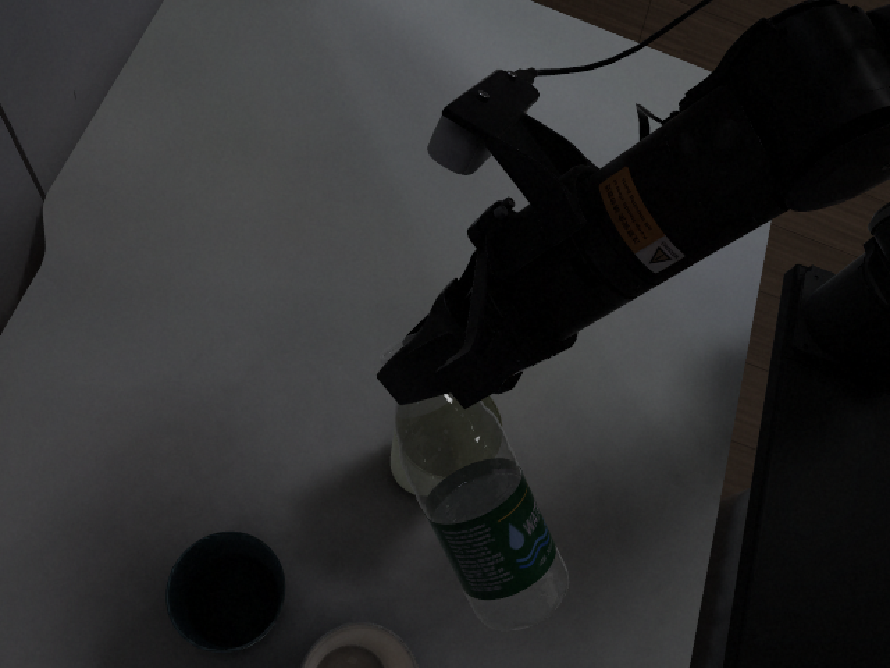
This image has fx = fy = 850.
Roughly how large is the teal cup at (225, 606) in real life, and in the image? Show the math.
Actual size ≈ 7.2 cm
Opposite edges: (225, 531), (225, 652)
Apparent size = 652 - 531 = 121 px
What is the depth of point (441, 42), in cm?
82.9
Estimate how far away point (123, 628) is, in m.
0.59
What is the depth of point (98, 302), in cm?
67.5
